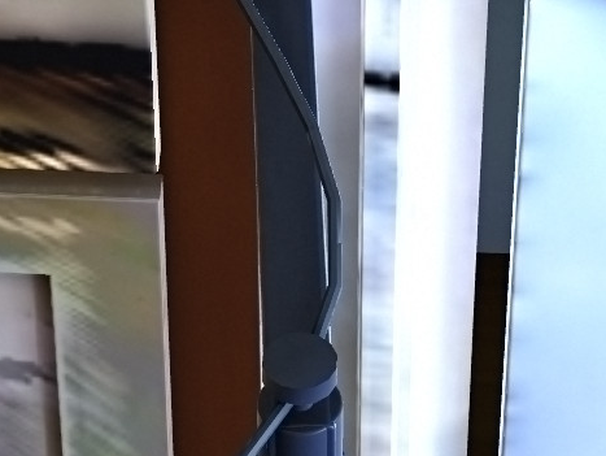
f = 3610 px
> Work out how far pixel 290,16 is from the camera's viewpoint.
It's 1.2 m away.
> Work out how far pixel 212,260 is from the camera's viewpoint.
It's 1.8 m away.
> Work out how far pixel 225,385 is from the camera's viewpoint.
It's 1.8 m away.
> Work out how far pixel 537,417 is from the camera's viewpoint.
It's 1.8 m away.
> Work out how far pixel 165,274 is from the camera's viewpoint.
It's 1.8 m away.
